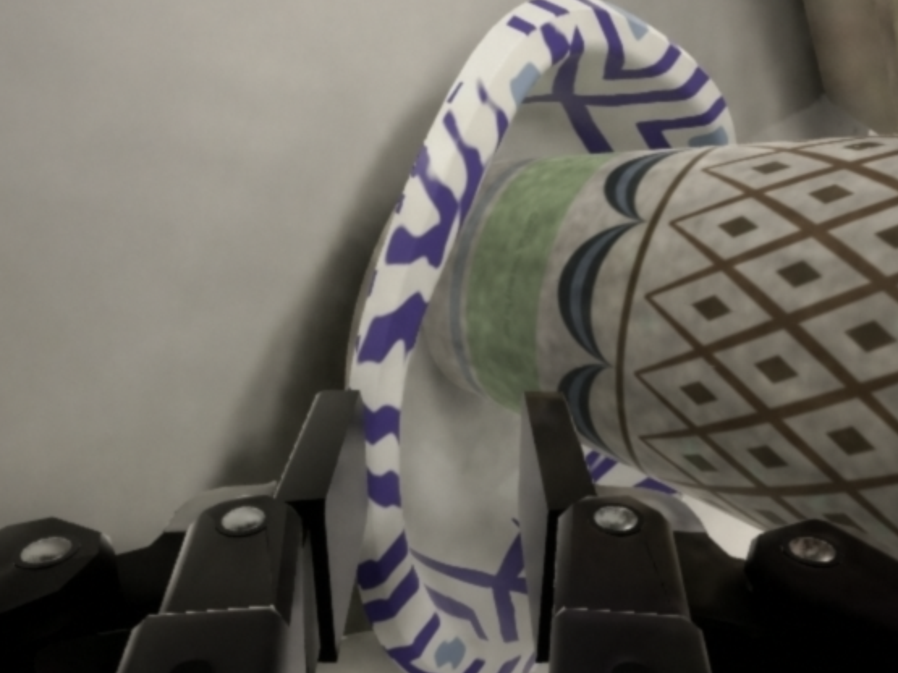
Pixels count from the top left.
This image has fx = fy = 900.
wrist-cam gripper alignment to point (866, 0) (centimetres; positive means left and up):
[-13.7, +7.2]
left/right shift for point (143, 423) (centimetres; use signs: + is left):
+5.0
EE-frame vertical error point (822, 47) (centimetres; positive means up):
+5.7
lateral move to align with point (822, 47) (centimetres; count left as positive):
-13.9
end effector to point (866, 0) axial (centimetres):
18.8
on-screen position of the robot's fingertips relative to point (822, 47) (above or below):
below
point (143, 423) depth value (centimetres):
15.0
